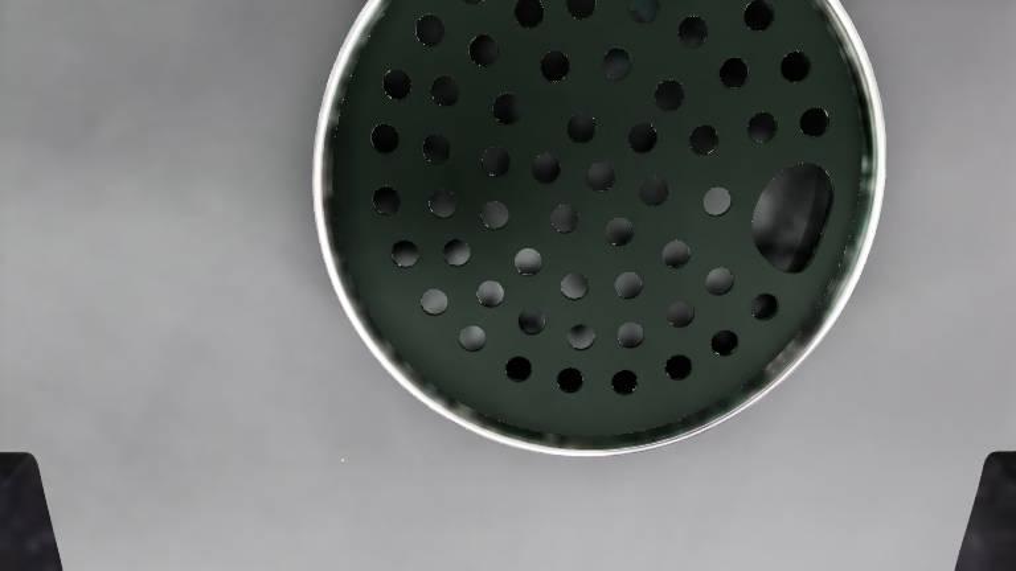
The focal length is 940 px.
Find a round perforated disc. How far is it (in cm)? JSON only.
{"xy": [372, 238], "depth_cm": 15.0}
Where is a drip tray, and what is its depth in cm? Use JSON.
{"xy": [849, 49], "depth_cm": 14.0}
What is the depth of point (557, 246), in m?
0.151
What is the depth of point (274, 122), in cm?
18.0
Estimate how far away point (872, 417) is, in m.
0.193
